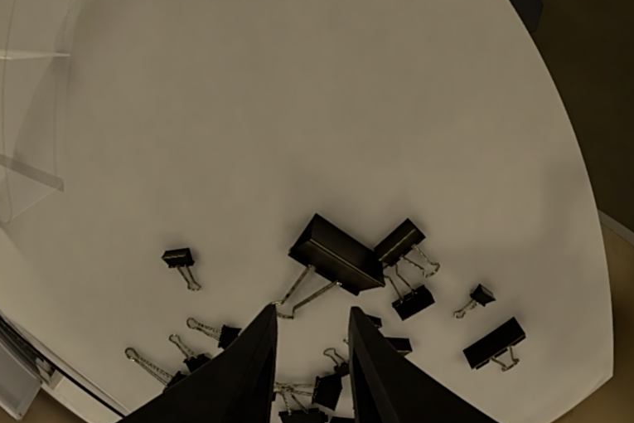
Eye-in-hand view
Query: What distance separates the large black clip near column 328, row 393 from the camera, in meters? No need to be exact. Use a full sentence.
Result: From the viewpoint of this photo, the large black clip near column 328, row 393 is 0.22 m away.
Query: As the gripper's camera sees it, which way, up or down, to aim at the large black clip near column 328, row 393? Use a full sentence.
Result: In image space, the end effector points at the large black clip near column 328, row 393 after moving down.
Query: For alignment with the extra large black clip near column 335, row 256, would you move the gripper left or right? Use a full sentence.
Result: From the hand's current position, the extra large black clip near column 335, row 256 is to the right.
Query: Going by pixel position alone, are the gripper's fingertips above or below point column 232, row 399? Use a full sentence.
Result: The gripper's fingertips appear above point column 232, row 399 in the photo.
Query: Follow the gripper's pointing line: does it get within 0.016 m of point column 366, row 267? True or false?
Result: False
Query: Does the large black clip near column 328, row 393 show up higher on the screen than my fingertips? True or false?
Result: False.
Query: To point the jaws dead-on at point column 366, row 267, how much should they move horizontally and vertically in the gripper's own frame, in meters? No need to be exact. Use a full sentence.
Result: The alignment correction needed for point column 366, row 267 in the gripper's frame is 0.03 m to the right and 0.02 m down.
